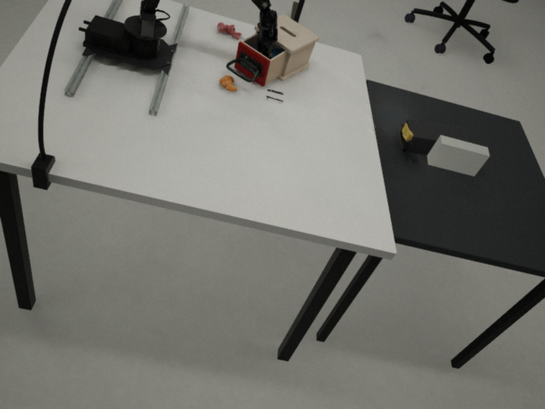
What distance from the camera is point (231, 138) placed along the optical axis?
132.2 cm

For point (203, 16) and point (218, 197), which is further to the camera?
point (203, 16)

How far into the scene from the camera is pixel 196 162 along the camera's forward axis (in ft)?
4.028

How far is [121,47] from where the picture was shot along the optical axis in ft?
4.539

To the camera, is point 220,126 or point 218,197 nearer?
point 218,197

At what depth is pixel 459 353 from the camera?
186.0 cm

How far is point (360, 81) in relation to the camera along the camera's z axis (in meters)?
1.680

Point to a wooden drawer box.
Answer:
(265, 72)

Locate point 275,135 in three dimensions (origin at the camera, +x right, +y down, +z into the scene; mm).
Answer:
(9, -188, 1376)

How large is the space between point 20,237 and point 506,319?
1.490 m

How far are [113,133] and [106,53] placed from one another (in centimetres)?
29.8

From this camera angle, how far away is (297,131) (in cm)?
141.4

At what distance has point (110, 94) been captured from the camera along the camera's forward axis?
4.314 feet

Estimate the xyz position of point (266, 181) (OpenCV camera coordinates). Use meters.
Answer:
(-0.015, -0.057, 1.247)

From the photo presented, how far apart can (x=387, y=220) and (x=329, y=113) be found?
411 millimetres

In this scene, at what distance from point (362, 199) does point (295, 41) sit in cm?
55.0

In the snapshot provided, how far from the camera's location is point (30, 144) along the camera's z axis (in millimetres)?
1132

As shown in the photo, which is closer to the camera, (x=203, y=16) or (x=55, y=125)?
(x=55, y=125)
